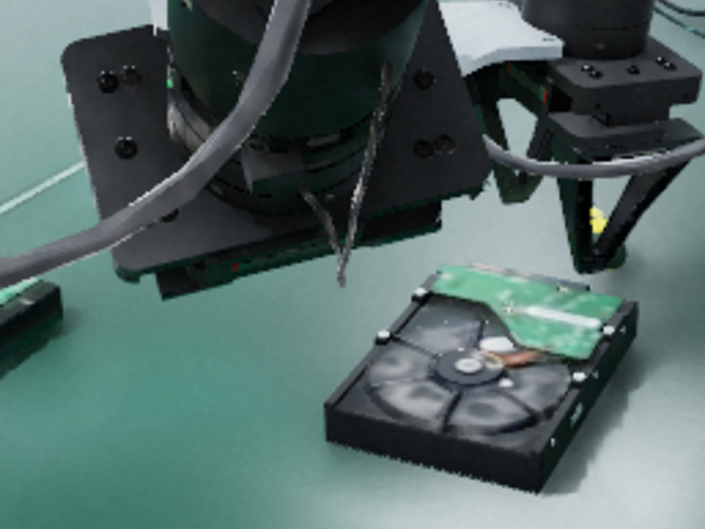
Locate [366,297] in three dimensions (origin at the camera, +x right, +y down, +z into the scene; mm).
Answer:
(7, 17, 896)

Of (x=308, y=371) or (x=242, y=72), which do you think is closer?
(x=242, y=72)

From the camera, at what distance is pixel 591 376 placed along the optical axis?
2.564 ft

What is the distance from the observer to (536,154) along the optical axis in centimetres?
83.6

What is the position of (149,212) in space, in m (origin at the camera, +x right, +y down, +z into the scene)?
(-0.036, -0.009, 0.305)

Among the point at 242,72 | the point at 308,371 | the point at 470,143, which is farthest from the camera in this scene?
the point at 308,371

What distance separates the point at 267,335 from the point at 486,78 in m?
0.172

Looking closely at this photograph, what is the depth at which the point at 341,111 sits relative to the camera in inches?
15.03

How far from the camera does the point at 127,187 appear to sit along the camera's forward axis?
0.444 m

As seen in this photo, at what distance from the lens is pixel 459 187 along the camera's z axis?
1.487 ft

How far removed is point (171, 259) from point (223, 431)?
0.357 metres

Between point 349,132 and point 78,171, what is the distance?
65.6 centimetres

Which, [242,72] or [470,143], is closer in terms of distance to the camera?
[242,72]

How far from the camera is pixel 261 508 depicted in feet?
2.414

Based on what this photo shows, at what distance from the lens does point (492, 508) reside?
0.733m

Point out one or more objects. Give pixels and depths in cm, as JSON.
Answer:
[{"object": "hard drive", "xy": [462, 357], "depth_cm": 79.1}]

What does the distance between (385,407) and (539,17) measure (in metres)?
0.182

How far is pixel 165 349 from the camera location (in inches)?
33.60
